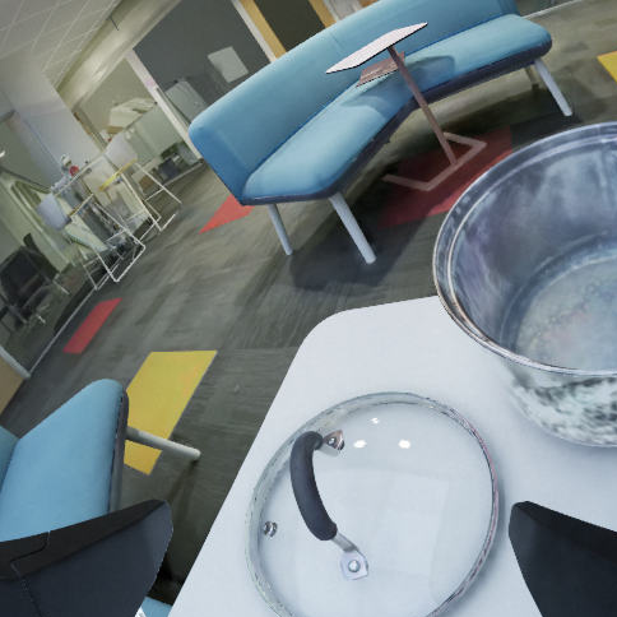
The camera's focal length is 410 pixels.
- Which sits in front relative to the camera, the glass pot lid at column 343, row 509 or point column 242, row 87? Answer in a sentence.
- It's the glass pot lid at column 343, row 509.
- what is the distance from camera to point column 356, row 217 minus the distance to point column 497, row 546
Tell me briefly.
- 1.71 m.
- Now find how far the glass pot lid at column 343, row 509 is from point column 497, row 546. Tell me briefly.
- About 0.09 m, straight-line.
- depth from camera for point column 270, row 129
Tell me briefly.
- Approximately 1.72 m.
